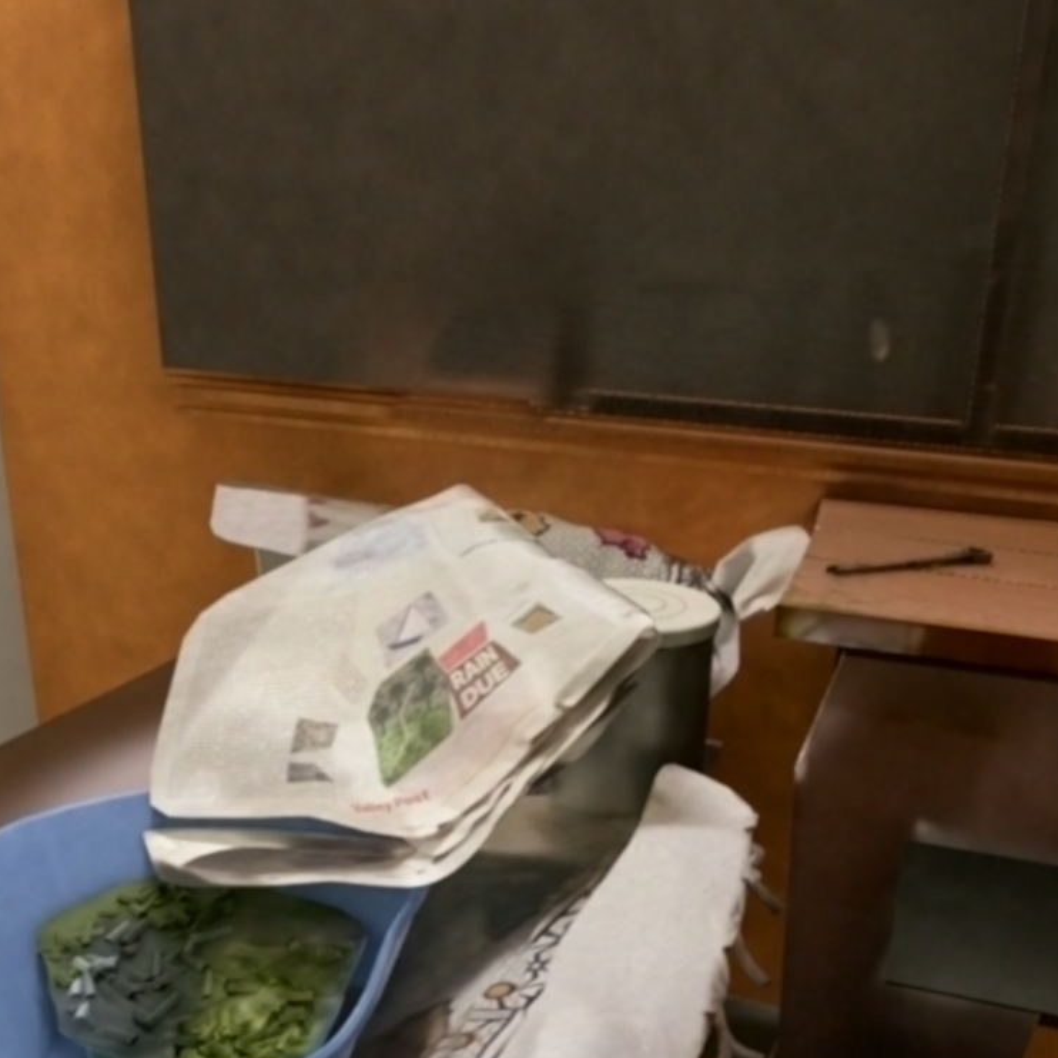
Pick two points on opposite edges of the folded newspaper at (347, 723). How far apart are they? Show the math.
Real size ≈ 44.1 cm
Edges: (174, 885), (542, 544)
Size in the image = √((542 − 174)² + (885 − 544)²) = 502 px
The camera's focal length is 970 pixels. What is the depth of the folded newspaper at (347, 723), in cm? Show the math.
Depth = focal length × real size / size in the image = 970 × 44.1 / 502 = 85.2 cm
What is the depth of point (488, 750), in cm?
78.2
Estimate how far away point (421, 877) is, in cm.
71.3
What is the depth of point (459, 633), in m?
0.880
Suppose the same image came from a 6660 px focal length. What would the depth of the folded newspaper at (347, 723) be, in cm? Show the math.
Depth = focal length × real size / size in the image = 6660 × 44.1 / 502 = 585.1 cm
